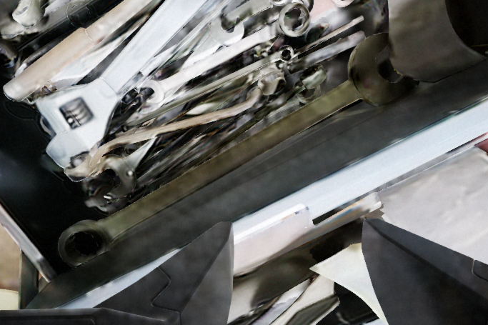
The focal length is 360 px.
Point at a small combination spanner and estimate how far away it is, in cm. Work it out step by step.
Position in the image: (161, 85)
Opposite edges: (153, 89), (309, 12)
Size in the image = sqrt((309 - 153)^2 + (89 - 12)^2) = 174 px
Physical size: about 12.7 cm
Distance = focal length * physical size / size in the image = 360 * 12.7 / 174 = 26.3 cm
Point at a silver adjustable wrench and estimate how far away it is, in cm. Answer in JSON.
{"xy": [66, 111], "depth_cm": 27.5}
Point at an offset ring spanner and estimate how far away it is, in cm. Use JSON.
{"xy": [269, 85], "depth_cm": 26.1}
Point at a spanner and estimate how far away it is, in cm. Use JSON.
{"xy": [191, 181], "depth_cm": 26.2}
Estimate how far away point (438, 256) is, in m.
0.075
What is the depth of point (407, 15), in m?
0.222
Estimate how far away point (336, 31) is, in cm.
26.1
